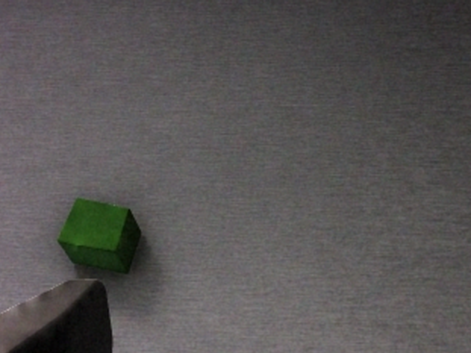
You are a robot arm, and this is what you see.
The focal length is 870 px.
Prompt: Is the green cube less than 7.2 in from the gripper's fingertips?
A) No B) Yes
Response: A) No

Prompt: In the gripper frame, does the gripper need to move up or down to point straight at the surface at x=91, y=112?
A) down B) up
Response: A) down

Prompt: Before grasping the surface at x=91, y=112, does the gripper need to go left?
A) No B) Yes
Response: B) Yes

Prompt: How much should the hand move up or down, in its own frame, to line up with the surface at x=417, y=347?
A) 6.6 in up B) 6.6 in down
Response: B) 6.6 in down

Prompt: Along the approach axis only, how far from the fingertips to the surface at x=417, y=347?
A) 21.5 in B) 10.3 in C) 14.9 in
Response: B) 10.3 in

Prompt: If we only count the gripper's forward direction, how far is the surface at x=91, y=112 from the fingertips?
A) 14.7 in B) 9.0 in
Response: A) 14.7 in

